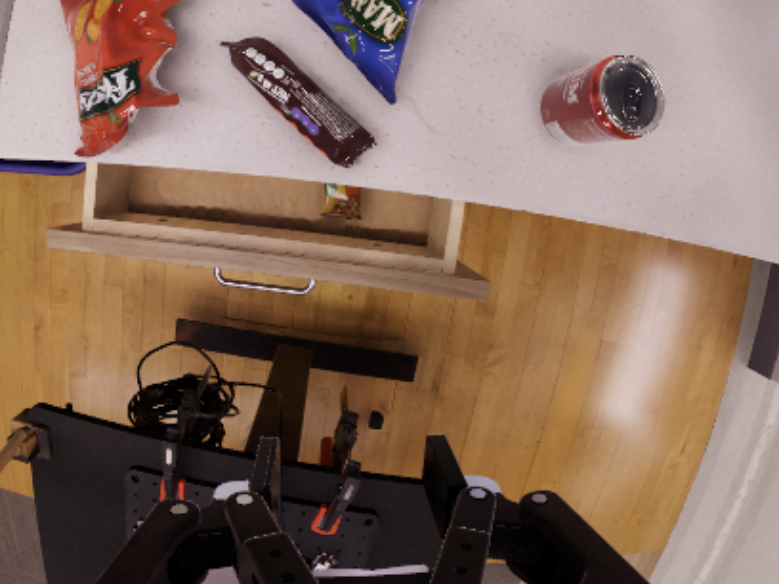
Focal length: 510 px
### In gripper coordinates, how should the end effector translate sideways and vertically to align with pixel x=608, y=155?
23.5 cm to the right, then 12.9 cm up

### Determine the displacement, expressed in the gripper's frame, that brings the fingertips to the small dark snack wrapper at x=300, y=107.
2.5 cm to the left, then 15.3 cm up, then 20.9 cm forward

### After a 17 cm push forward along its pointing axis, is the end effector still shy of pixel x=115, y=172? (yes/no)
Yes

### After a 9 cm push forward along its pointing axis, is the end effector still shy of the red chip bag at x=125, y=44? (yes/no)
Yes

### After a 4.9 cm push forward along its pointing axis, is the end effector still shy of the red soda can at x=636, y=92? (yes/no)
Yes

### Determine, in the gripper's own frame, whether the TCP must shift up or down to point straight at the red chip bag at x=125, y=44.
Up

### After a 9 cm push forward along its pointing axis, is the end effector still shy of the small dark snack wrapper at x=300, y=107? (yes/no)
Yes

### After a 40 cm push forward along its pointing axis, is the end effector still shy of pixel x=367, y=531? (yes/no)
No

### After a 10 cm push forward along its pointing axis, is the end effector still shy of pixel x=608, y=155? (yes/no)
Yes

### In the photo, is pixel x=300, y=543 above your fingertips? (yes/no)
No

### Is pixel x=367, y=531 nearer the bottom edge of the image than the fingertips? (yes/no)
Yes

